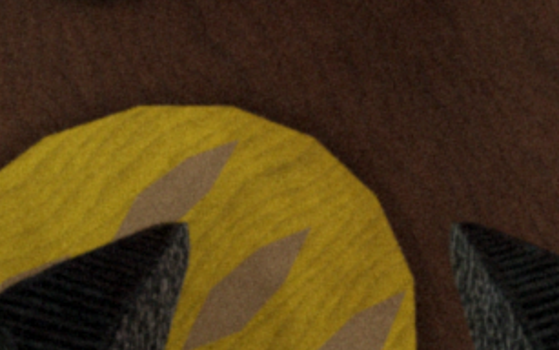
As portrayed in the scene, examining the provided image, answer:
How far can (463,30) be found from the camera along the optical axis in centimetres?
27.9

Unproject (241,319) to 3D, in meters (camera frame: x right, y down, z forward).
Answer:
(-0.010, 0.039, 0.225)

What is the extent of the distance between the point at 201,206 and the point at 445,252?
7.4 centimetres

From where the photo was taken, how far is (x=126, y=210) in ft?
0.762

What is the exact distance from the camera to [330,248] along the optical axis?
0.774 ft

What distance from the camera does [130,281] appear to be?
152 millimetres

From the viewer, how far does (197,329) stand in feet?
0.729

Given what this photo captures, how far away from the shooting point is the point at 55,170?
0.768 feet

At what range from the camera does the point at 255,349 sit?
0.222 metres

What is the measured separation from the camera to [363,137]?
25.7 cm

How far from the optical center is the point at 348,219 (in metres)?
0.240

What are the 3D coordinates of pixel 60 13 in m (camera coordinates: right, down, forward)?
(-0.069, -0.051, 0.259)

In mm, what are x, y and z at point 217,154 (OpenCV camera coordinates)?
(-18, -6, 243)
